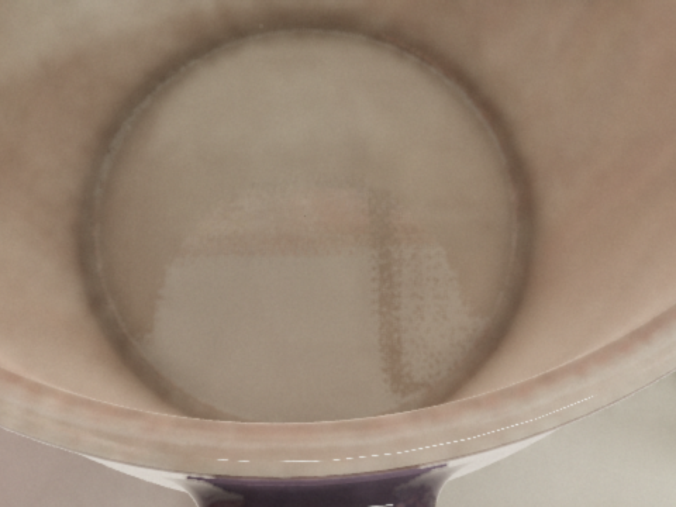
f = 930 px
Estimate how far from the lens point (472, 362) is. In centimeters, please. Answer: Around 13.2 centimeters.
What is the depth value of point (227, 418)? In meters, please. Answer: It's 0.129 meters away.
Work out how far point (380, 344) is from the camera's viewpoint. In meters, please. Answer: Roughly 0.133 meters from the viewpoint.
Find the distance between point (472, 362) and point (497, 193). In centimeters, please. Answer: About 2.6 centimeters apart.
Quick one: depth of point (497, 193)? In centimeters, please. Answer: I'd say 14.0 centimeters.
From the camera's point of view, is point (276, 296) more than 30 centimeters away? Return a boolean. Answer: False
